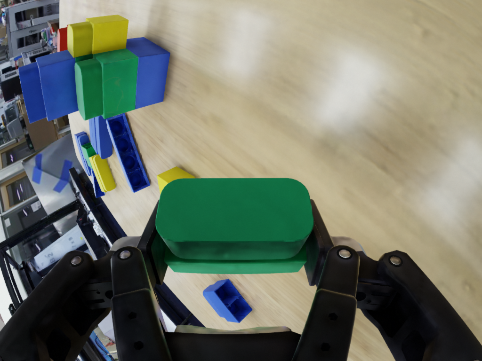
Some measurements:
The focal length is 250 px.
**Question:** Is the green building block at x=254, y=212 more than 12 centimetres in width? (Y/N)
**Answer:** N.

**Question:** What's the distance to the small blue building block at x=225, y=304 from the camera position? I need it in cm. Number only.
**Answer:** 32.4

